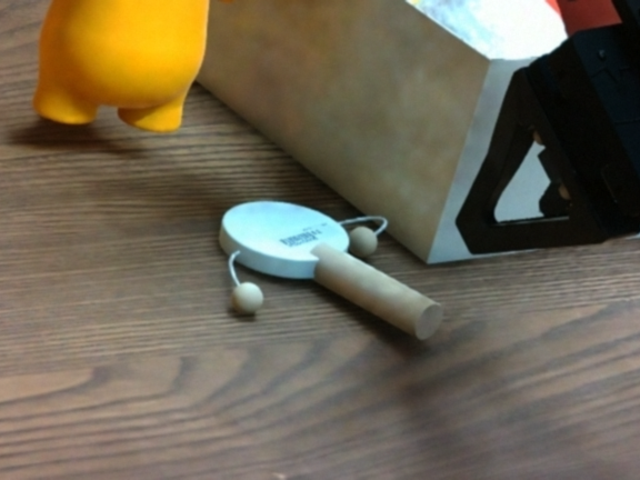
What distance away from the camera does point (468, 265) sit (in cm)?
133.5

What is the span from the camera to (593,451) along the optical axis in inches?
48.08

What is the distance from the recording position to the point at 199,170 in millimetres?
1348

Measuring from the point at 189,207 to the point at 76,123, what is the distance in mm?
55

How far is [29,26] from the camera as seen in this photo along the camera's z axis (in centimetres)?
143.3

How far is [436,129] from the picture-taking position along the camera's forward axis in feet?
4.300

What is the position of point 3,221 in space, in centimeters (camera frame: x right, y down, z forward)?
(-12.0, -0.7, 126.1)

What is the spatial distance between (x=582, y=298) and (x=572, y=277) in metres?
0.018

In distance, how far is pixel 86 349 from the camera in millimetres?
1189

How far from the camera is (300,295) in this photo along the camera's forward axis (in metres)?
1.272

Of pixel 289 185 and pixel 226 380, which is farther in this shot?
pixel 289 185

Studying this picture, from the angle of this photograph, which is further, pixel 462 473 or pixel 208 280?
pixel 208 280

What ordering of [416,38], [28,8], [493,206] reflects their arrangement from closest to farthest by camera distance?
[493,206] → [416,38] → [28,8]

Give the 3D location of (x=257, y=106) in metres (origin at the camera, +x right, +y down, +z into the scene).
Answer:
(-0.026, -0.056, 1.394)

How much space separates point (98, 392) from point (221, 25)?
28.6cm

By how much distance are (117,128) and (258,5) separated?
0.266 feet

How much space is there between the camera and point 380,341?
1.255 meters

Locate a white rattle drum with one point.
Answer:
(258, 238)
